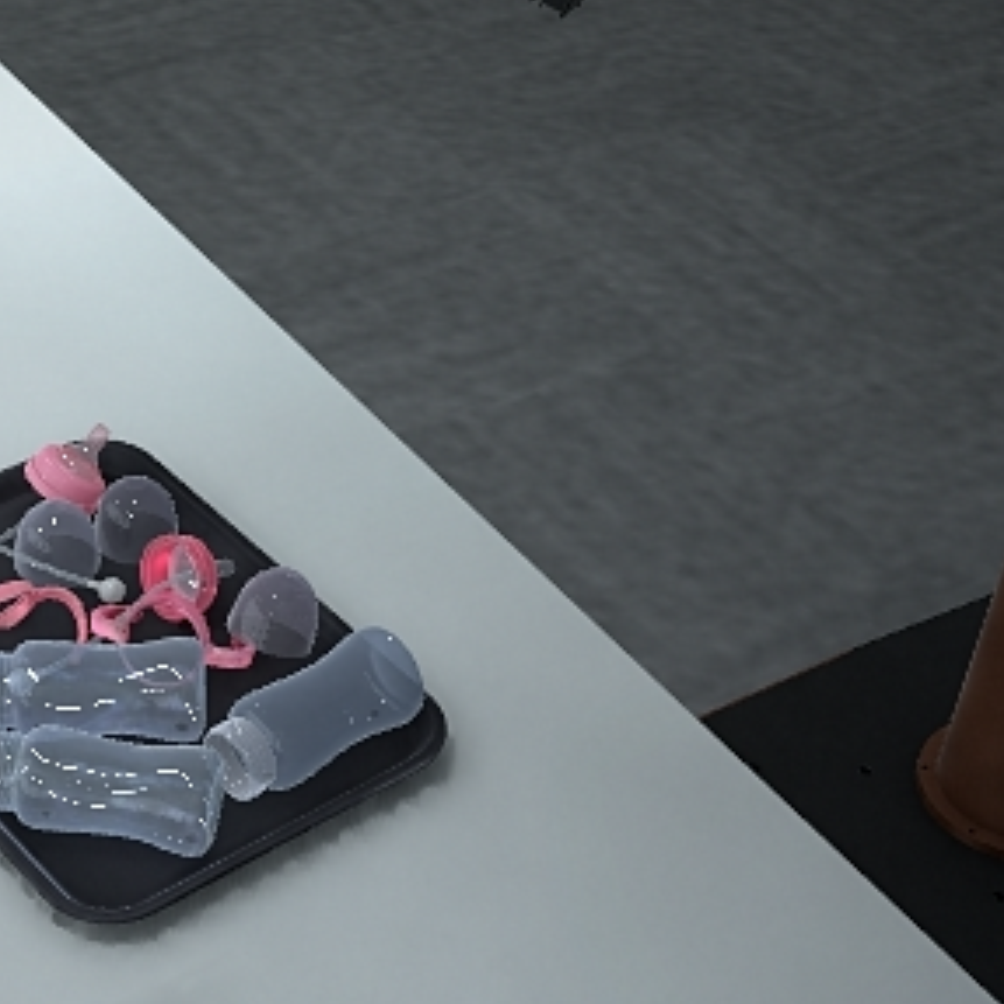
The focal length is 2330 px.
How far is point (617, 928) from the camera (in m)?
1.446
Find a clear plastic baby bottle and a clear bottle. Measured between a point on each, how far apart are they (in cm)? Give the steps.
Clear plastic baby bottle: at (362, 676), depth ≈ 150.8 cm
Clear bottle: at (33, 683), depth ≈ 149.2 cm
Difference across the image ≈ 21.1 cm
Depth difference = 150.8 − 149.2 = 1.6 cm
Straight-line distance = √(difference across the image² + depth difference²) = √(21.1² + 1.6²) = 21.2 cm
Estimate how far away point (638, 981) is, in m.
1.416
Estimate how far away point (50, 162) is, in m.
2.074
